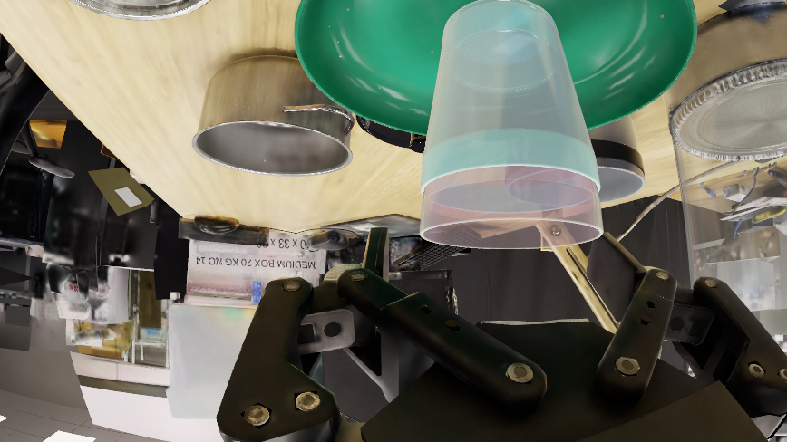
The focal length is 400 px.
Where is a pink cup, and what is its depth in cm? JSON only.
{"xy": [562, 218], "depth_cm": 12.0}
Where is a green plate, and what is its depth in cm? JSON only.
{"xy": [353, 33], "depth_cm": 17.9}
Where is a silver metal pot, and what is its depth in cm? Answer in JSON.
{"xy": [255, 132], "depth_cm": 32.7}
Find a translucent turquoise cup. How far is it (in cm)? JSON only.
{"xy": [506, 110], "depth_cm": 12.9}
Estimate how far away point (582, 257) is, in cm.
48.2
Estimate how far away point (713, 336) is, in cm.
10.4
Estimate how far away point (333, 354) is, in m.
1.00
